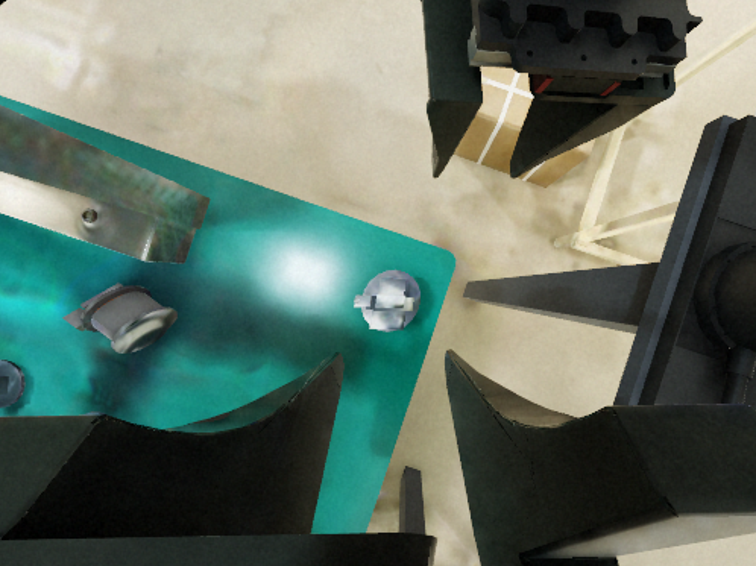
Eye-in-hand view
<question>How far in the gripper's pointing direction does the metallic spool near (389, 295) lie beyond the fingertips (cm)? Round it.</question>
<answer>3 cm</answer>
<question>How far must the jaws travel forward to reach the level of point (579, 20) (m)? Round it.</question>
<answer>0.04 m</answer>
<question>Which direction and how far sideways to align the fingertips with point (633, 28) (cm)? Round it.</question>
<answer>right by 8 cm</answer>
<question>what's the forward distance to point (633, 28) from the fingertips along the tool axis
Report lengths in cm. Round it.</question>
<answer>4 cm</answer>
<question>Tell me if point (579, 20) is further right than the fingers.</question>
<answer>yes</answer>
